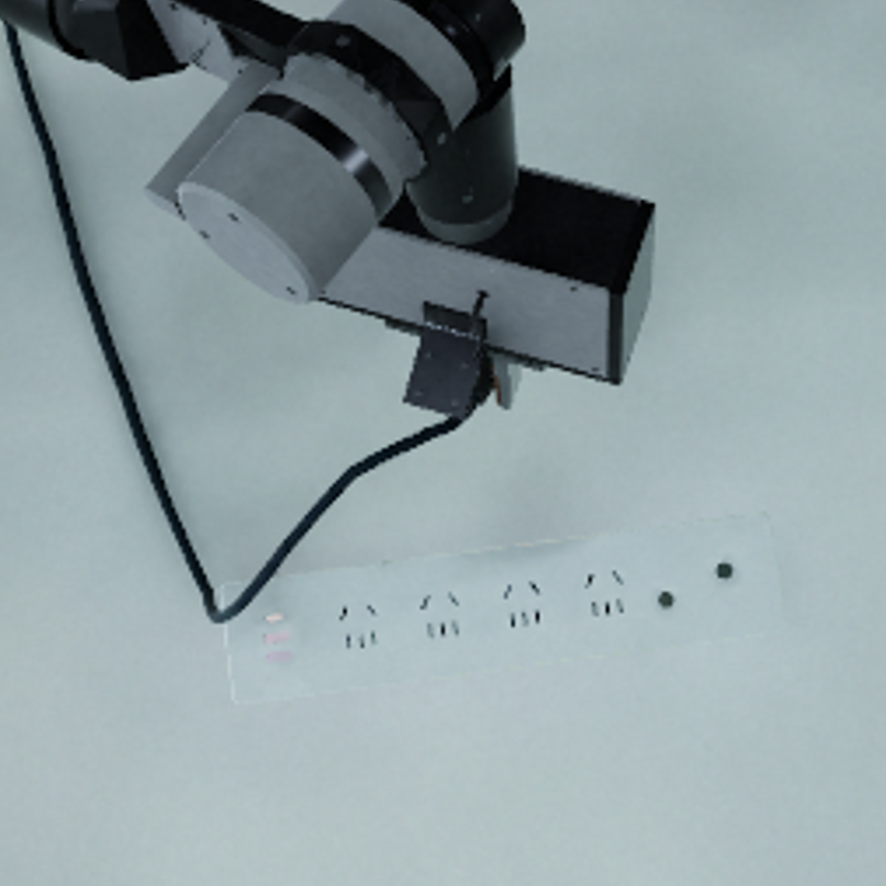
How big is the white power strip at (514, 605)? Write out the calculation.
Physical size ≈ 27.7 cm
Opposite edges: (228, 644), (776, 571)
Size in pixels = sqrt((776 - 228)^2 + (644 - 571)^2) = 553 px
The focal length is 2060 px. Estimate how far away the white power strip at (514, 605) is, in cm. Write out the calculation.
Distance = focal length * physical size / size in pixels = 2060 * 27.7 / 553 = 103.2 cm
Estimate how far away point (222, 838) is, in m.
1.026
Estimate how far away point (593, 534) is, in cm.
103.7
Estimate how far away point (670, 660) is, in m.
1.030
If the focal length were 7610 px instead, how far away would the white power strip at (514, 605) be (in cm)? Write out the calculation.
Distance = focal length * physical size / size in pixels = 7610 * 27.7 / 553 = 381.2 cm
